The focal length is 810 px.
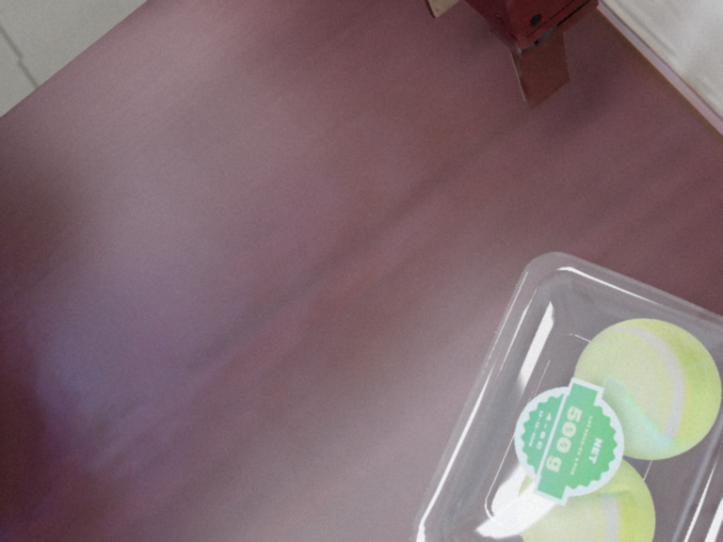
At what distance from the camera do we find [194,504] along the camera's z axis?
0.497 meters

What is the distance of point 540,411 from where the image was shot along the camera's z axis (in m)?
0.389

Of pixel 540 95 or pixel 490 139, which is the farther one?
pixel 490 139

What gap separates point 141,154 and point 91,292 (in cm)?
9.9

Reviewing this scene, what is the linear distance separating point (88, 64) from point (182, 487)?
0.305 m

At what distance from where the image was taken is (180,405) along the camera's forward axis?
1.681ft

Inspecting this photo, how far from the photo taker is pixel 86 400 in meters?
0.526

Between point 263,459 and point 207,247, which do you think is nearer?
point 263,459

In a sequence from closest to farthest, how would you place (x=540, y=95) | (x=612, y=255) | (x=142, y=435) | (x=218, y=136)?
(x=540, y=95) < (x=612, y=255) < (x=142, y=435) < (x=218, y=136)

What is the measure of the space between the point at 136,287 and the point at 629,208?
316mm

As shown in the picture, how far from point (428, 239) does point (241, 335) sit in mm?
133

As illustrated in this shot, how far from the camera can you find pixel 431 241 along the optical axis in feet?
1.648

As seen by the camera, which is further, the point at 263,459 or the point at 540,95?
the point at 263,459

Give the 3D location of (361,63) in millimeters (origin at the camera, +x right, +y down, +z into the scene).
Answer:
(0, -138, 537)

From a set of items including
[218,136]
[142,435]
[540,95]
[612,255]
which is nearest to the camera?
[540,95]

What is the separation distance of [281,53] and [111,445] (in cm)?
28.2

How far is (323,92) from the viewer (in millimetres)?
538

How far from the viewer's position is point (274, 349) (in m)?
0.508

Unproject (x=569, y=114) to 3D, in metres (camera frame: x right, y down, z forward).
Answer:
(0.129, -0.097, 0.502)

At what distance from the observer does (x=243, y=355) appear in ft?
1.677

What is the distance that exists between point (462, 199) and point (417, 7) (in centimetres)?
13.8

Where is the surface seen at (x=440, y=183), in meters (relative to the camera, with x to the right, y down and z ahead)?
(0.049, -0.055, 0.509)

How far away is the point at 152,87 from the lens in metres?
0.565
